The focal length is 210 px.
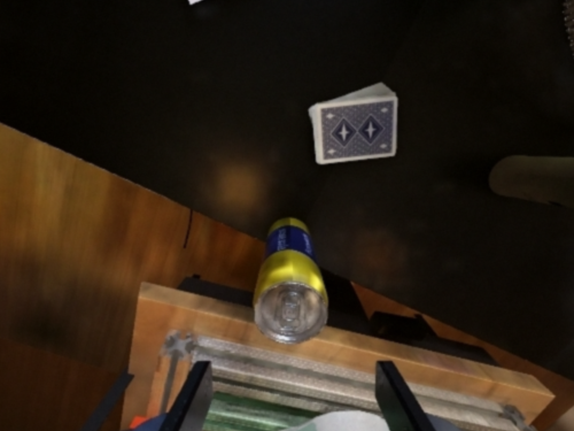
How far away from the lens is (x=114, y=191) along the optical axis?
102.2 centimetres

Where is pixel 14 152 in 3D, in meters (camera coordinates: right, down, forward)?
(-1.237, -0.289, 0.969)

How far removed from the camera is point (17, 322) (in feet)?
4.085

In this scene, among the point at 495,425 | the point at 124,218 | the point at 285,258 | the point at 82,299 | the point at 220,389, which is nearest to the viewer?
the point at 285,258

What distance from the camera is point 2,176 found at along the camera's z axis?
1001 mm

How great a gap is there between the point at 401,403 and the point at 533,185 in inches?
10.60

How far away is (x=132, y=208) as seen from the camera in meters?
1.047

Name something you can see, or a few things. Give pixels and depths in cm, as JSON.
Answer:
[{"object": "drink can", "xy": [301, 291], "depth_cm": 15.1}]

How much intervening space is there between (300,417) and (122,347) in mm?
1517

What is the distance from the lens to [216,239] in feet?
3.590

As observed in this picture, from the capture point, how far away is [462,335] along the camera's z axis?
127.2 centimetres

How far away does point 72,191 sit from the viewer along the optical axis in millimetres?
1022

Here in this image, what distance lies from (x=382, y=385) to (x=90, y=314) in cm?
169.3

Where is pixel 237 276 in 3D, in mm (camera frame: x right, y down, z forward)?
(-268, 325, 1157)

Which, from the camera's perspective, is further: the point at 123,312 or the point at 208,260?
the point at 123,312

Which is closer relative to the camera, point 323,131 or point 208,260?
point 323,131

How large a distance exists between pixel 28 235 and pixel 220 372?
1.492 m

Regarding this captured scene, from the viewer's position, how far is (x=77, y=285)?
3.850 ft
